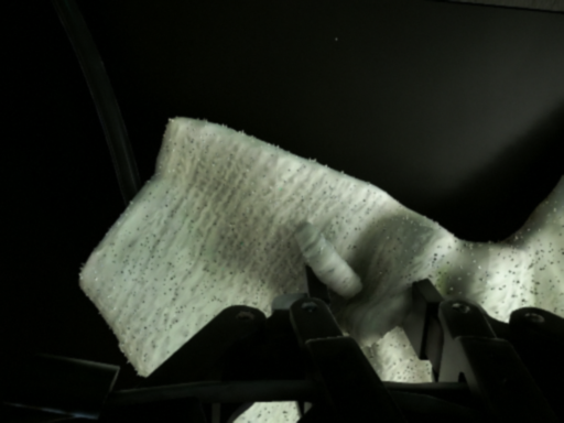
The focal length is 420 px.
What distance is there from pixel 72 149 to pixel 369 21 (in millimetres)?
148

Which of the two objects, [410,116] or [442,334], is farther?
[410,116]

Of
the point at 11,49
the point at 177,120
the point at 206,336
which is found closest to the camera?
the point at 206,336

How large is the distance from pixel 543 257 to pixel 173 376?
0.147 metres

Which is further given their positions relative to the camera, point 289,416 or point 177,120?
point 289,416

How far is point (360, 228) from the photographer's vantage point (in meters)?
0.157

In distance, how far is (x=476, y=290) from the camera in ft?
0.483

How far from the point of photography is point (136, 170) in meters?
0.168

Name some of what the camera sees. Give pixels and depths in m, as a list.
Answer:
- black cable [131,184]: 0.166 m

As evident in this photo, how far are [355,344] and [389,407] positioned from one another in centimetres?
2.1

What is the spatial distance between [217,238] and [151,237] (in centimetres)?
2.6

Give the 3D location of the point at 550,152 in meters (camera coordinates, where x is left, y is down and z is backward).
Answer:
(-0.128, -0.028, -0.198)

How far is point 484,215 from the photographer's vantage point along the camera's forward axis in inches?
8.11

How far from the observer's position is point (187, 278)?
6.57 inches

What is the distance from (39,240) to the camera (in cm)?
20.9

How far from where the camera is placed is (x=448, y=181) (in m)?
0.201

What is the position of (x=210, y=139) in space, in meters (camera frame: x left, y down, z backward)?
(0.026, -0.026, -0.152)

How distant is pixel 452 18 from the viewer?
0.596 ft
